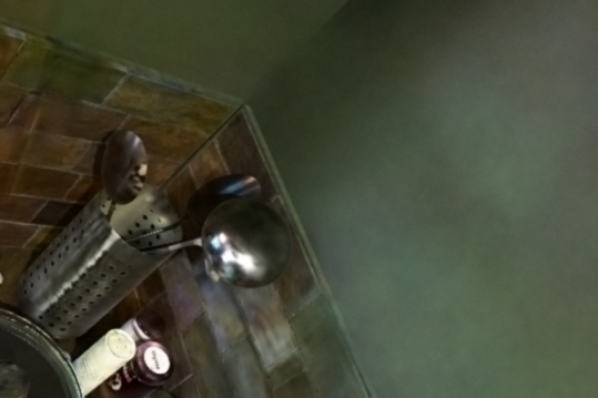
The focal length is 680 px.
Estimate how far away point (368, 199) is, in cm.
61.9
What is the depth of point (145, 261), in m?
0.672
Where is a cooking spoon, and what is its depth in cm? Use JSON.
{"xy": [128, 184], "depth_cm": 64.7}
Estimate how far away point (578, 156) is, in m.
0.500
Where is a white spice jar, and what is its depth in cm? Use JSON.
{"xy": [93, 361], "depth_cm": 69.3}
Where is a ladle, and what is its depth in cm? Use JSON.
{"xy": [234, 249], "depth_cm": 58.9}
